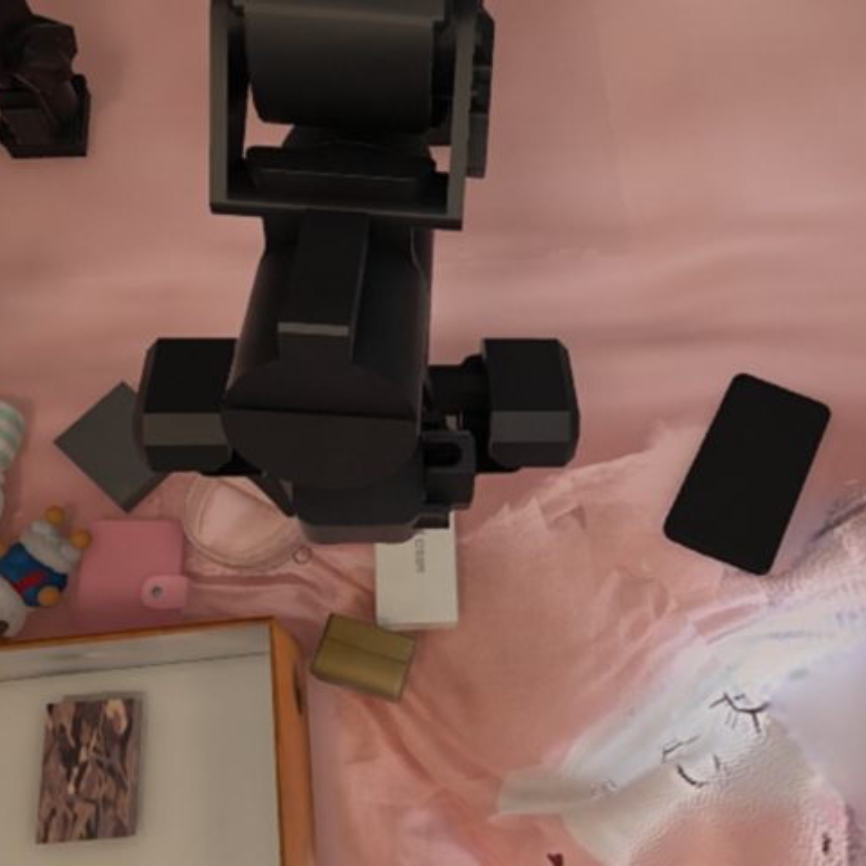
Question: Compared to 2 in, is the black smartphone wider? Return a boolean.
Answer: true

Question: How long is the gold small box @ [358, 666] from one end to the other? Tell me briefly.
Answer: 2.3 in, roughly.

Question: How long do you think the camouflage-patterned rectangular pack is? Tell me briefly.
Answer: Probably 3.3 in.

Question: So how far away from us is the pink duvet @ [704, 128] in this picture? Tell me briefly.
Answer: Its depth is about 30.4 in.

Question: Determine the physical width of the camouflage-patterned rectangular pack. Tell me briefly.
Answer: About 2.3 in.

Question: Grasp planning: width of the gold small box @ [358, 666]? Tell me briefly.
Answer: I'd estimate 1.6 in.

